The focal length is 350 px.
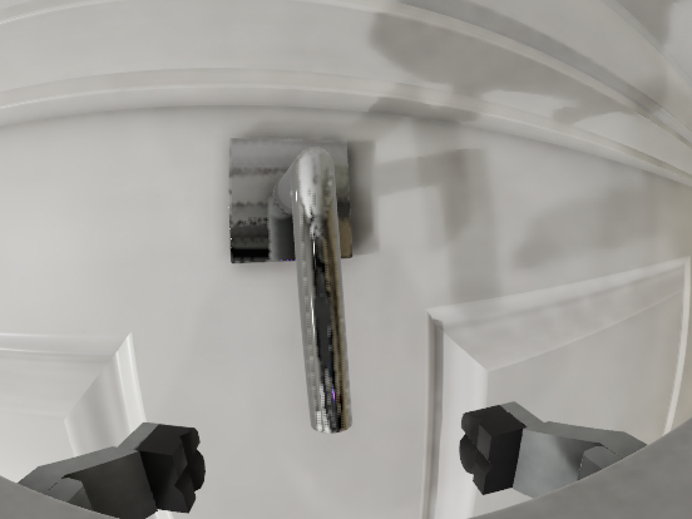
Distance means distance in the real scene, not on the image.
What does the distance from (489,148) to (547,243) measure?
9.4 cm

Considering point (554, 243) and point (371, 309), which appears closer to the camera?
point (371, 309)

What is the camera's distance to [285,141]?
17.7cm

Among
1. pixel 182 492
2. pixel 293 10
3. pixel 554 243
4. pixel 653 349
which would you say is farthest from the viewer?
pixel 653 349

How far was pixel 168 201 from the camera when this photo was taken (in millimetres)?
168

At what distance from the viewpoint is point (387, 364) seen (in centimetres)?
20.8

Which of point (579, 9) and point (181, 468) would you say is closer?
point (181, 468)

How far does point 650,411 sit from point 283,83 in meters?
0.630

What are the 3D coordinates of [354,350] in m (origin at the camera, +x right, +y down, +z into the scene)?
(0.005, 0.053, 0.201)

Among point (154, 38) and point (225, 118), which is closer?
point (154, 38)

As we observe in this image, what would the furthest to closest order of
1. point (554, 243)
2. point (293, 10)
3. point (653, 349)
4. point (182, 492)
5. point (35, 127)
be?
1. point (653, 349)
2. point (554, 243)
3. point (35, 127)
4. point (293, 10)
5. point (182, 492)

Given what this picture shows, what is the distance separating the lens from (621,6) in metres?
0.207

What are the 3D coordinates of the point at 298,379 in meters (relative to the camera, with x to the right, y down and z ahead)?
(-0.026, 0.068, 0.190)

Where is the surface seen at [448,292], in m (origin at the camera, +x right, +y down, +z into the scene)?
(0.067, 0.022, 0.223)

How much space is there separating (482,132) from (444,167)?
5.0 cm

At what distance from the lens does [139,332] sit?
0.162 meters

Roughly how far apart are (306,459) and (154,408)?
0.095 metres

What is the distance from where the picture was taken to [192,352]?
6.75 inches

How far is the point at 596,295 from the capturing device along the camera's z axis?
11.71 inches

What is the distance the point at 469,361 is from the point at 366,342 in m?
0.086

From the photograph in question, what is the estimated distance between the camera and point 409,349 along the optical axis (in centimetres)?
21.3

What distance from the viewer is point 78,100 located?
0.134 m

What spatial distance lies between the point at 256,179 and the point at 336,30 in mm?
84
